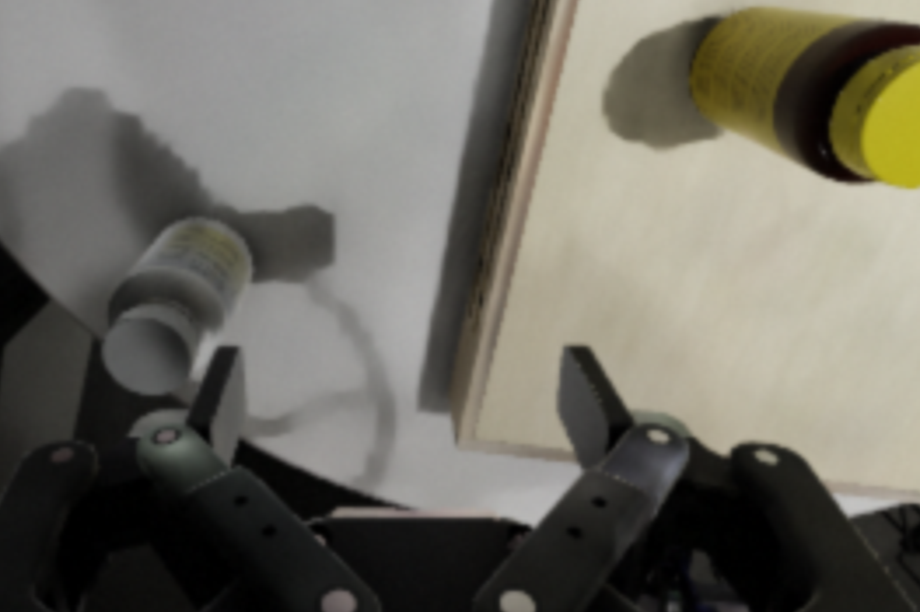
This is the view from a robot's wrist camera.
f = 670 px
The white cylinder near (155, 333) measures 4 cm across.
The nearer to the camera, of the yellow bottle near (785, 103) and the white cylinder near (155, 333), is the yellow bottle.
